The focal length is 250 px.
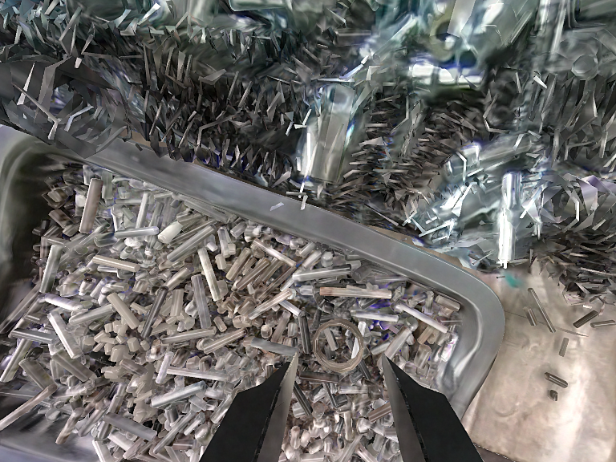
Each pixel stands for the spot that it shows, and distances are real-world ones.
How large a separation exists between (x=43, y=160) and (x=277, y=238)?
113 mm

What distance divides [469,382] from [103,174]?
0.215 m

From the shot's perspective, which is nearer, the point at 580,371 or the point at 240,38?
the point at 240,38

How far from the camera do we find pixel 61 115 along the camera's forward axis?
0.127 meters

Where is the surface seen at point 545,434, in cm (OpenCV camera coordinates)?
(14.9, 12.7, 13.8)

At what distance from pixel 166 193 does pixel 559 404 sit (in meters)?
0.258

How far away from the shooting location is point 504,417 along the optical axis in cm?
14.1

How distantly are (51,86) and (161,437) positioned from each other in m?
0.168

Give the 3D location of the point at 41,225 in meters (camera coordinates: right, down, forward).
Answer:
(-0.133, -0.003, 0.148)

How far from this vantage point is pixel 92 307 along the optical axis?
15.9 cm

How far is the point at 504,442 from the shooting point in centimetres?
14.1

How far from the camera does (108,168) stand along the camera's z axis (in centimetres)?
13.3

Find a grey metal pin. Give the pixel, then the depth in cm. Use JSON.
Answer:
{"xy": [7, 422], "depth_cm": 15.0}

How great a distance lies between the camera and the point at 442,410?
2.36 inches

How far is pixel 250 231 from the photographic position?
0.136m

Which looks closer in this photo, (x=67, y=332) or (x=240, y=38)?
(x=240, y=38)

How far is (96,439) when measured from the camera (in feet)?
0.489

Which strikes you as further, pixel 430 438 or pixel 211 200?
pixel 211 200
